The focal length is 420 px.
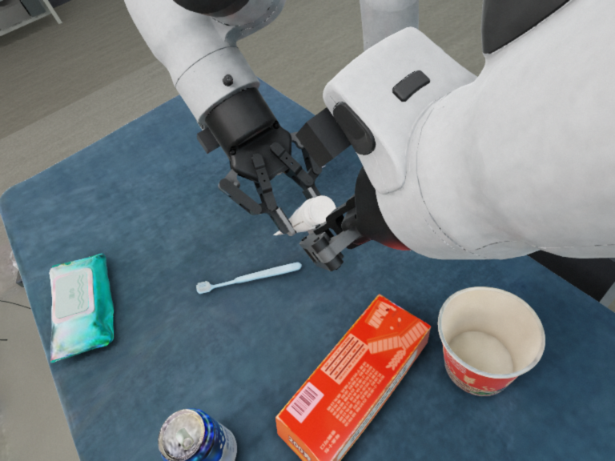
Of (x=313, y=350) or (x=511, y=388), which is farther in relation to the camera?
(x=313, y=350)

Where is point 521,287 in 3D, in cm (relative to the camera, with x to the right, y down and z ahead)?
(31.9, 8.5, 62.0)

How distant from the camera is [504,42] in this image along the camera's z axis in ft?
0.53

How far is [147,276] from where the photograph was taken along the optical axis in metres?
0.77

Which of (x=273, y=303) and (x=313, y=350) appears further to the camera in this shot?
(x=273, y=303)

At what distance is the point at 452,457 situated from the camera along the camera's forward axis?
0.50 meters

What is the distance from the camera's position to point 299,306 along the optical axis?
0.67 metres

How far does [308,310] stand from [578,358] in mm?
375

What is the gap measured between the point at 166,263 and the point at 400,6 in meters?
0.64

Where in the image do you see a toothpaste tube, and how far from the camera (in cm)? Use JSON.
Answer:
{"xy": [299, 214], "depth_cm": 47.5}

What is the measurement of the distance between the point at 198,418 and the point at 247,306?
0.737ft

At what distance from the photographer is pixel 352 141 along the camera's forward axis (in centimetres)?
22.8

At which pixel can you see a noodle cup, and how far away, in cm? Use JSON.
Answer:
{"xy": [495, 327], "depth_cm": 55.9}

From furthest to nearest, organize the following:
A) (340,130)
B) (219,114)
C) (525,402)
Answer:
(525,402)
(219,114)
(340,130)

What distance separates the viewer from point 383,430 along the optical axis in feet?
1.76

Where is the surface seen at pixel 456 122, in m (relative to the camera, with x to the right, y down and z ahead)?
(0.063, -0.046, 0.175)

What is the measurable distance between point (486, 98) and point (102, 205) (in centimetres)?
92.0

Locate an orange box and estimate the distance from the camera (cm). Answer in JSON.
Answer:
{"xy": [386, 358], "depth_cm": 54.0}

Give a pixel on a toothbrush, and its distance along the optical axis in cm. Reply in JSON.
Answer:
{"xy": [250, 277], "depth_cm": 71.0}

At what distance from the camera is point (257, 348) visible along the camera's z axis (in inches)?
25.14

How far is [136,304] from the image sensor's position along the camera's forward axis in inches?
28.82
